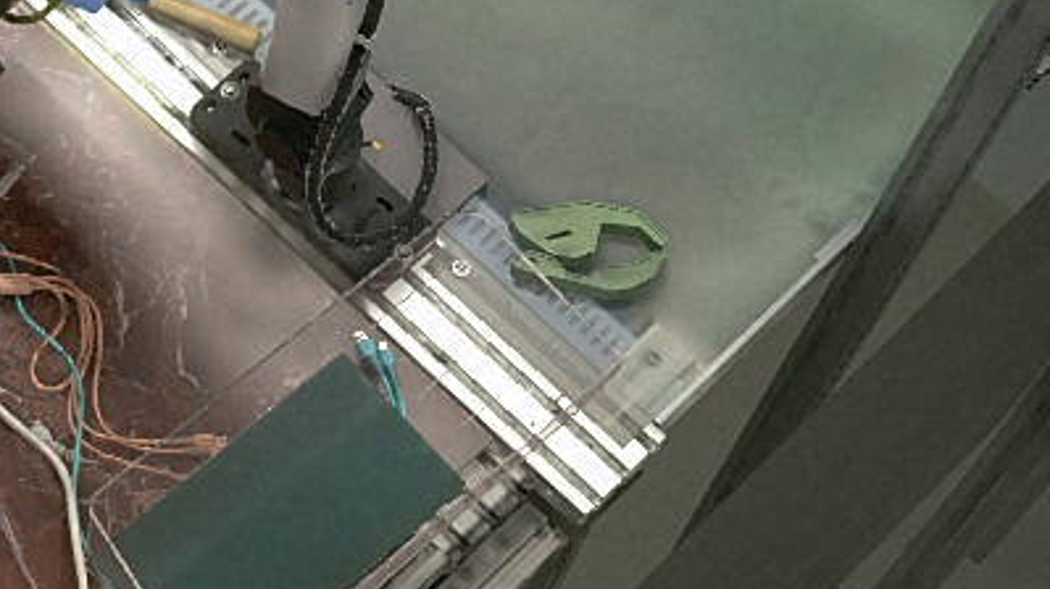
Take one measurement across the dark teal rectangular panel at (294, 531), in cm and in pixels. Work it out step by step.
Physical size ≈ 11.2 cm
Endpoints: (226, 446), (339, 588)
Size in pixels = √((339 − 226)² + (588 − 446)²) = 181 px
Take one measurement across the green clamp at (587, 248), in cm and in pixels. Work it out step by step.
Physical size ≈ 11.1 cm
Endpoints: (511, 233), (660, 263)
Size in pixels = √((660 − 511)² + (263 − 233)²) = 152 px
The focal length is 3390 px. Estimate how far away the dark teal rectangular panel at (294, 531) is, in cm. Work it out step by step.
Distance = focal length × physical size ÷ size in pixels = 3390 × 11.2 ÷ 181 = 209.8 cm
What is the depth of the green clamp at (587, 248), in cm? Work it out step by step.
Distance = focal length × physical size ÷ size in pixels = 3390 × 11.1 ÷ 152 = 247.6 cm
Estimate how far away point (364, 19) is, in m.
2.297
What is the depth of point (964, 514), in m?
2.715
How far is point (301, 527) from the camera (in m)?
2.055
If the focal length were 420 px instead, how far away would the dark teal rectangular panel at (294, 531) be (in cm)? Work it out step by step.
Distance = focal length × physical size ÷ size in pixels = 420 × 11.2 ÷ 181 = 26.0 cm
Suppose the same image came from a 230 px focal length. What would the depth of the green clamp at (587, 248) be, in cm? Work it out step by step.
Distance = focal length × physical size ÷ size in pixels = 230 × 11.1 ÷ 152 = 16.8 cm
